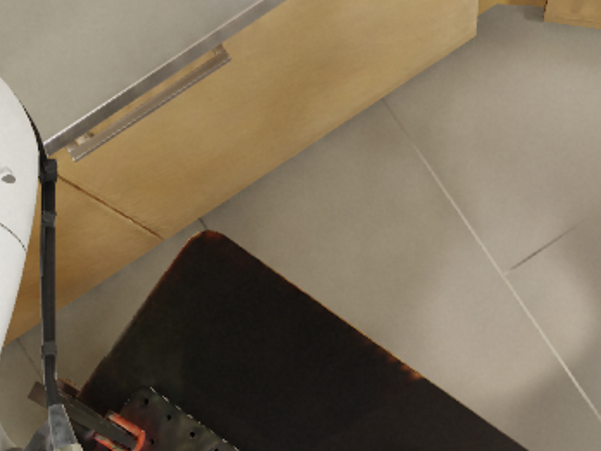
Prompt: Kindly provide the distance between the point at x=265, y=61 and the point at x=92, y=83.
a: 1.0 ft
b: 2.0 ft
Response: a

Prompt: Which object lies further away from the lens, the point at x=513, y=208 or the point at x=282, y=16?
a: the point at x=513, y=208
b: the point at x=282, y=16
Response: a

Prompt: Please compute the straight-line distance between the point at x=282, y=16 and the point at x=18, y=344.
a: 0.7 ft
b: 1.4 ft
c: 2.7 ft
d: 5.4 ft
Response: c

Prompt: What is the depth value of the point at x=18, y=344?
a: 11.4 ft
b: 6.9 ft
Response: b

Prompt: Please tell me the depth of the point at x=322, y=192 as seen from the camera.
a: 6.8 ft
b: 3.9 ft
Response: a

